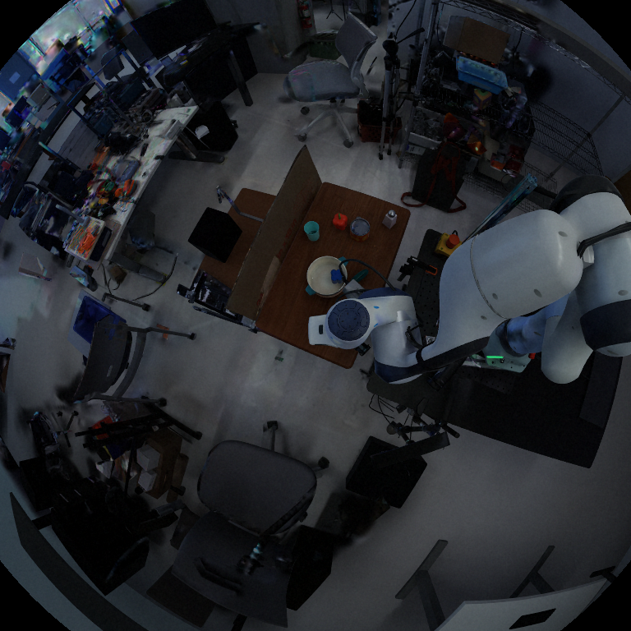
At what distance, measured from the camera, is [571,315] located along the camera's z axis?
33.1 centimetres

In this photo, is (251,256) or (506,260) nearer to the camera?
(506,260)

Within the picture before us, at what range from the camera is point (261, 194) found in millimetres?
1102

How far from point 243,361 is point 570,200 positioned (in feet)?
5.527

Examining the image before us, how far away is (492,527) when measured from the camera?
128.2 cm

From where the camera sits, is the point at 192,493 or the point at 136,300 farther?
the point at 136,300

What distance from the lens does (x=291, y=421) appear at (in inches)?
61.85

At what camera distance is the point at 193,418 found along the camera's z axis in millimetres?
1640

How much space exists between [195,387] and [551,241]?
1.882 meters

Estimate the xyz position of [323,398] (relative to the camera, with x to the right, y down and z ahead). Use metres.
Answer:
(0.046, 0.486, 1.570)

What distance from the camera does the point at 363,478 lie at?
1334 millimetres

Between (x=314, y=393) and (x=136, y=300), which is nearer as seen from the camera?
(x=314, y=393)

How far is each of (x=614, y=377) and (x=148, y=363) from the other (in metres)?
2.772

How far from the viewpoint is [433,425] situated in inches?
23.06

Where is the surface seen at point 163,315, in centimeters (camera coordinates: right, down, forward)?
(-109.2, 0.3, 176.6)

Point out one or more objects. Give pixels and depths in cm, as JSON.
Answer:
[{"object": "dark grey backpack", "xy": [438, 180], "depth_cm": 150.6}]

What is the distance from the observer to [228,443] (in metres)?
1.107

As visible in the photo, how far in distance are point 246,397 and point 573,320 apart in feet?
5.368
